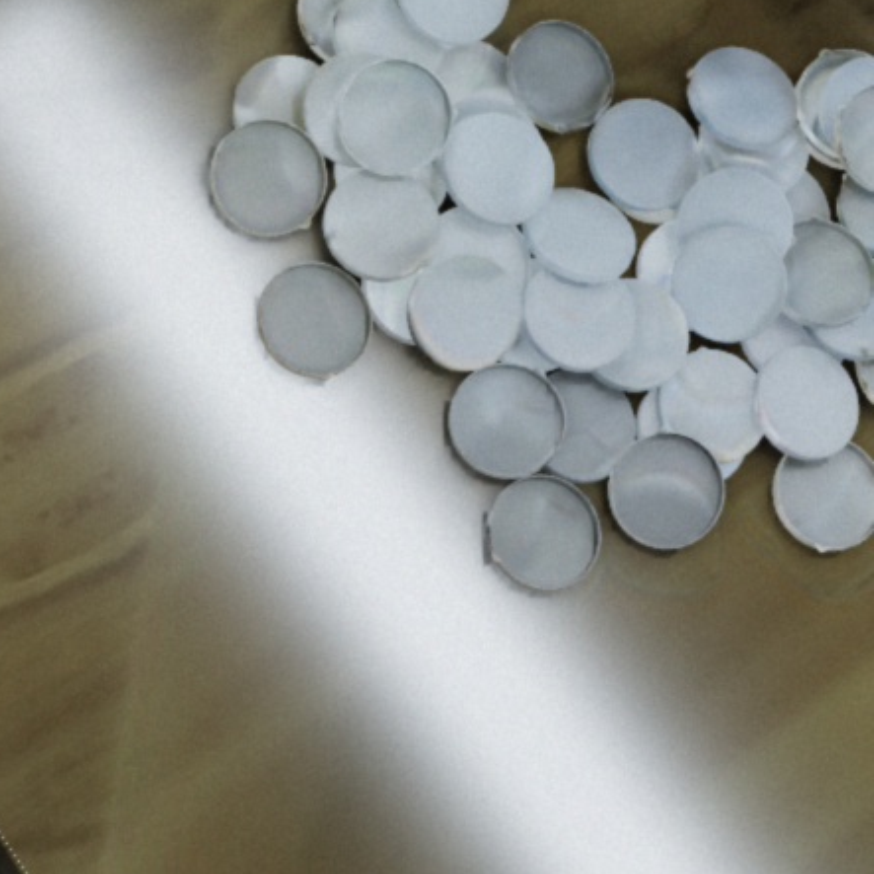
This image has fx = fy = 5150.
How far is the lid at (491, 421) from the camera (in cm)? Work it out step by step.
Real size ~ 5.5 cm
Edge pixels: (447, 421), (565, 421)
Apparent size = 565 - 447 = 118 px
Distance = focal length * real size / apparent size = 5150 * 5.5 / 118 = 240.0 cm
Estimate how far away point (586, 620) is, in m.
2.388
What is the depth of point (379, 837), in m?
2.337
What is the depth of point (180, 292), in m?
2.375
